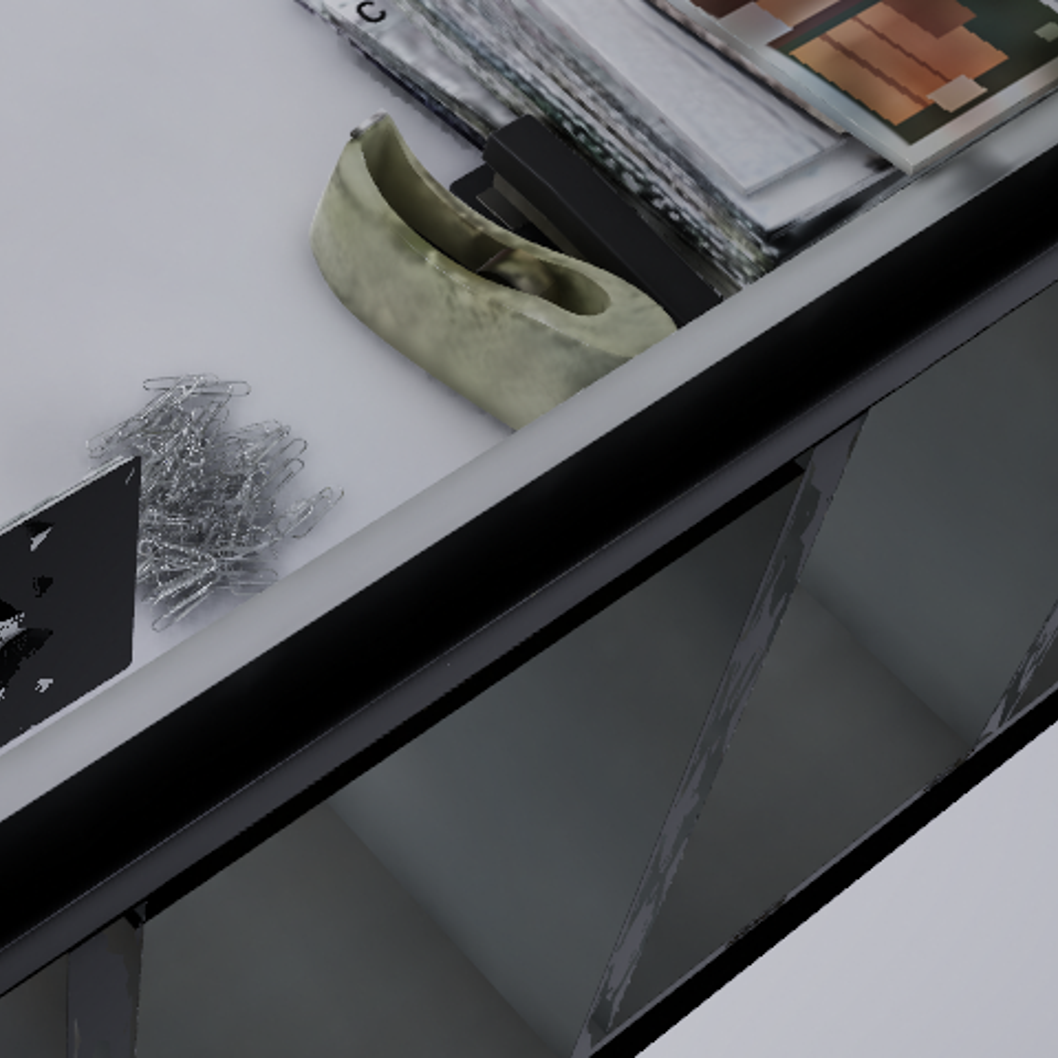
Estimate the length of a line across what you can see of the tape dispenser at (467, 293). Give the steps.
Real size ~ 7.1 cm
Edge pixels: (417, 365), (511, 233)
Size in pixels = sqrt((511 - 417)**2 + (365 - 233)**2) = 162 px
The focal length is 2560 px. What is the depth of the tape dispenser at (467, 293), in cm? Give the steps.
Depth = focal length * real size / size in pixels = 2560 * 7.1 / 162 = 112.2 cm
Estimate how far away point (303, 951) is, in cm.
177.4
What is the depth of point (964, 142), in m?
1.112
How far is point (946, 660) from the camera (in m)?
1.899
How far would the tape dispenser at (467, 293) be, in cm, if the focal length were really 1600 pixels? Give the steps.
Depth = focal length * real size / size in pixels = 1600 * 7.1 / 162 = 70.1 cm
